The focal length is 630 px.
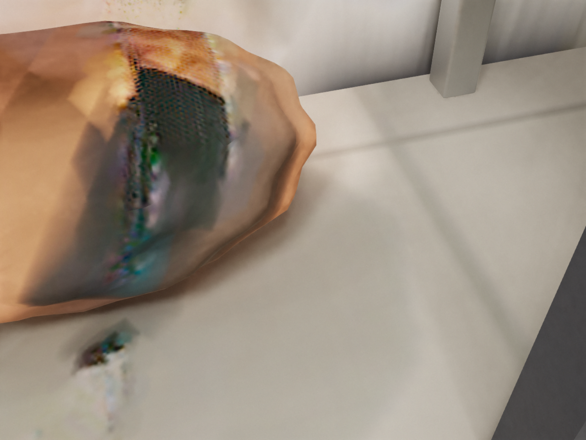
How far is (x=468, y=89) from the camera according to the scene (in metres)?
0.660

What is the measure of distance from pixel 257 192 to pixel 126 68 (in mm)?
124

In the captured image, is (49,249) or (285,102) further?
(285,102)

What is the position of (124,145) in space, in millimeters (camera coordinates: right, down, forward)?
(-105, -46, 392)

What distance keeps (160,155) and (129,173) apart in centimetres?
2.2

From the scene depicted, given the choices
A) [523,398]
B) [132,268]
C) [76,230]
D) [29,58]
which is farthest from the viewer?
[29,58]

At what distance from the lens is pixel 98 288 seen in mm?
401

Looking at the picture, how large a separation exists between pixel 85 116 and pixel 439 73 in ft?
1.292

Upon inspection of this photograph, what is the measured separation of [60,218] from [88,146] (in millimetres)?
47

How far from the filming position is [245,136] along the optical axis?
42.4cm

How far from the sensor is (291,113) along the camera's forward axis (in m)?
0.477

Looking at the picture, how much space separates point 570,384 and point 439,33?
1.468 ft

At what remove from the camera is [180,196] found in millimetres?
396

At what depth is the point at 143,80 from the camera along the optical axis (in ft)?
1.392

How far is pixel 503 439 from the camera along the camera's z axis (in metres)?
0.355

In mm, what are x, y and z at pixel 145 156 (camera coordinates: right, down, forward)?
(-92, -39, 393)

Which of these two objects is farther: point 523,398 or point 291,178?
point 291,178

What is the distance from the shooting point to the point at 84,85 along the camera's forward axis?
0.419 meters

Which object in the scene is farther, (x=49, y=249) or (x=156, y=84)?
(x=156, y=84)

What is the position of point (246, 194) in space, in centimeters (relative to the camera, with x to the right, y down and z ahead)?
(-3.1, -1.7, 42.6)

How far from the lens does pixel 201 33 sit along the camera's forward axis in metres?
0.492

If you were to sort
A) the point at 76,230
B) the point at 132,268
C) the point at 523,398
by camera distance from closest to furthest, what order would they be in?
the point at 523,398 < the point at 76,230 < the point at 132,268
